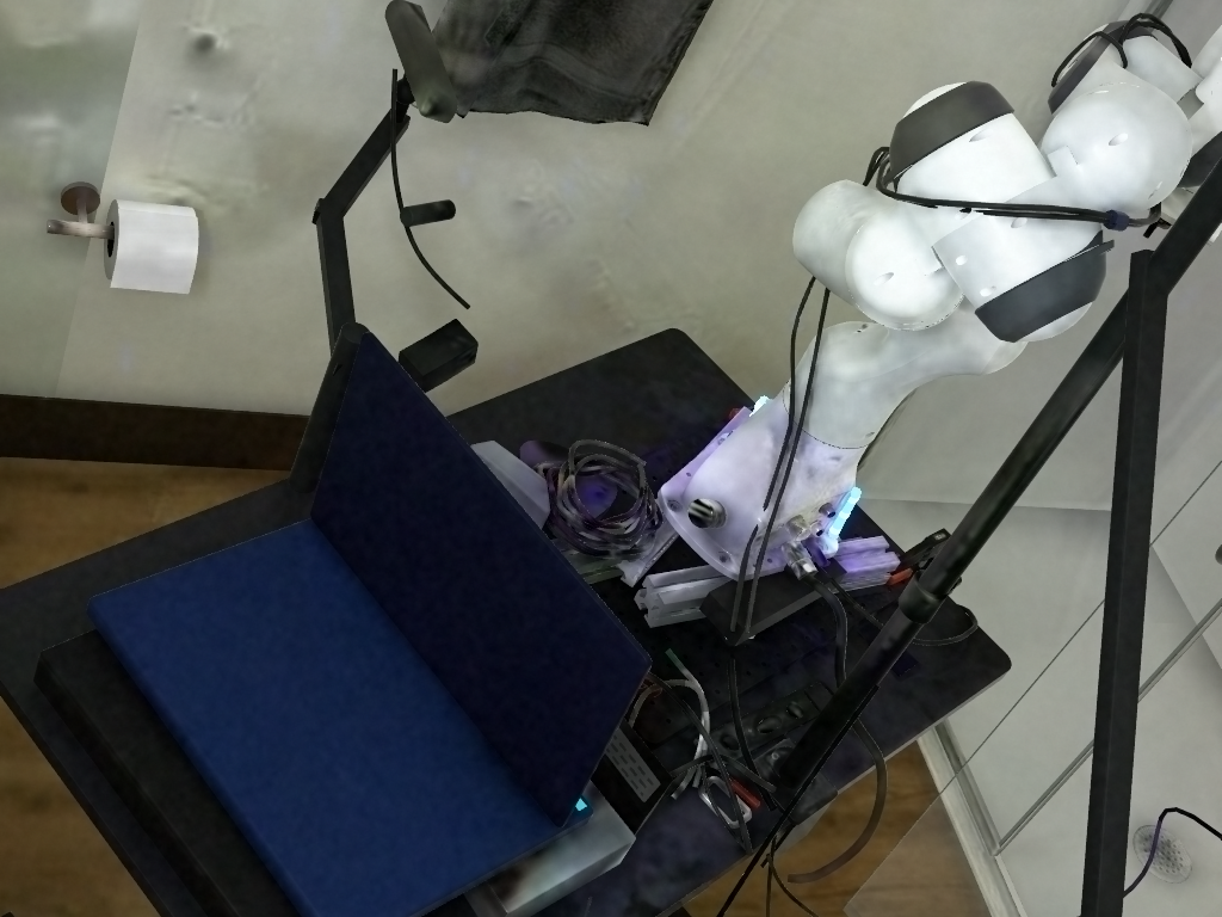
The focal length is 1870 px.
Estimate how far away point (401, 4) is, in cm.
198.8
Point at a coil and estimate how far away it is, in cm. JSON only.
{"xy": [563, 531], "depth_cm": 192.1}
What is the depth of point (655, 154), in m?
2.677
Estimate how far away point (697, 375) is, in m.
2.296
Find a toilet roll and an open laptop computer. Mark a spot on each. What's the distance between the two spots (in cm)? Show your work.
Toilet roll: at (154, 262), depth ≈ 243.1 cm
Open laptop computer: at (386, 639), depth ≈ 175.1 cm
Offset in the image plane ≈ 57.1 cm
Depth offset = 243.1 - 175.1 = 68.0 cm
Total distance = √(offset in the image plane² + depth offset²) = √(57.1² + 68.0²) = 88.8 cm
